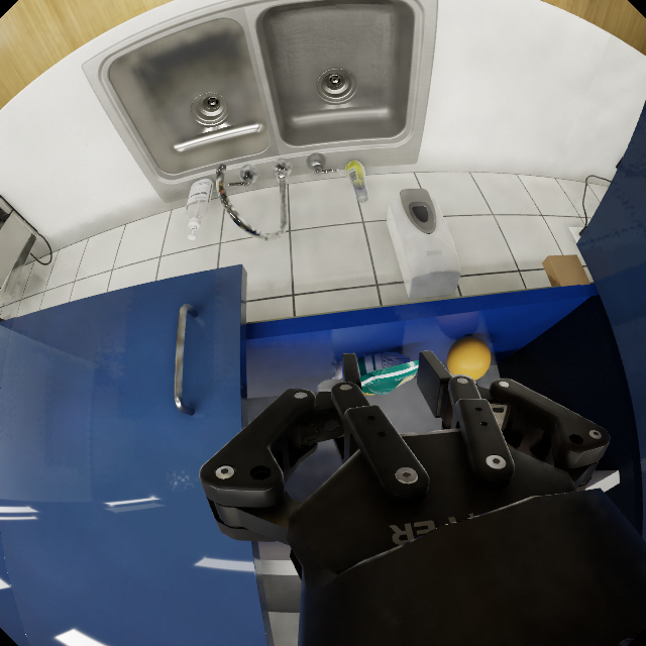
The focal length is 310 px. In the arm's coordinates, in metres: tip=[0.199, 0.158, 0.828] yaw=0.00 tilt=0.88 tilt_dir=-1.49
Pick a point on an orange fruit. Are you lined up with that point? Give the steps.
Orange fruit: at (462, 350)
Going straight down, the gripper lands at: (304, 23)
Gap right in the image ≈ 0.141 m
Gap up in the image ≈ -0.180 m
Image right, in the arm's axes = (cos(yaw), sin(yaw)) = (cos(0.00), sin(0.00)) = (1.000, 0.000)
Image up, in the arm's axes = (-sin(yaw), cos(yaw)) = (0.000, 1.000)
Move = gap right × image right + gap up × image up = 0.141 × (1.000, 0.000) + (-0.180) × (0.000, 1.000) = (0.141, -0.180) m
New position = tip + move = (0.199, 0.158) + (0.141, -0.180) = (0.340, -0.022) m
Distance to move = √(0.141² + (-0.180)²) = 0.229 m
Lined up (within 0.02 m)? 0.229 ≥ 0.02, so no
